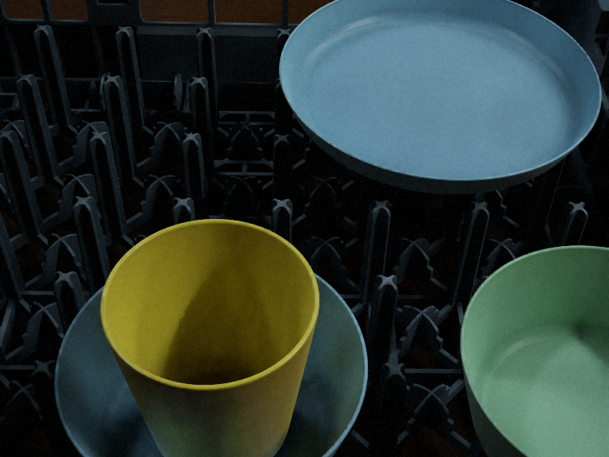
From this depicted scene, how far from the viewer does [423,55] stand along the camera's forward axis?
0.557 m

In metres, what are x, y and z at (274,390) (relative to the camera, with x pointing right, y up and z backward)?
(-0.010, -0.056, -0.304)

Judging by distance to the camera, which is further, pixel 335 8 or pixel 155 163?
pixel 155 163

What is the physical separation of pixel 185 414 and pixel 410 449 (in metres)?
0.207

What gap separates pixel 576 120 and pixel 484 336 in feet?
0.606

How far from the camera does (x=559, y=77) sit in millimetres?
542

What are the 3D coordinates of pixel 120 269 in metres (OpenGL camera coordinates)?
(-0.067, -0.015, -0.321)

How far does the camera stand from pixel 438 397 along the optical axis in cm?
45.6

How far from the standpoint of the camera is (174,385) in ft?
0.939

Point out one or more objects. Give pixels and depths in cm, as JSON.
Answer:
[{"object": "yellow cup", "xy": [207, 362], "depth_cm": 38.5}, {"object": "light blue plate", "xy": [512, 88], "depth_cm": 53.6}]

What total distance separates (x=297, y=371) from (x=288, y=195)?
0.229 m

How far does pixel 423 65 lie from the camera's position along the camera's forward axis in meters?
0.550

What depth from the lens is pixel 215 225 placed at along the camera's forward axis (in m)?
0.338

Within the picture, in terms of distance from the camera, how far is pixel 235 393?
29.0 centimetres

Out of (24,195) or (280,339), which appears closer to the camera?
(280,339)

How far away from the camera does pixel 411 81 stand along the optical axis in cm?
53.9

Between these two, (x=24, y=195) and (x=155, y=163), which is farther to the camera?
(x=155, y=163)

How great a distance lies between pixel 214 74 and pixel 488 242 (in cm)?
21.3
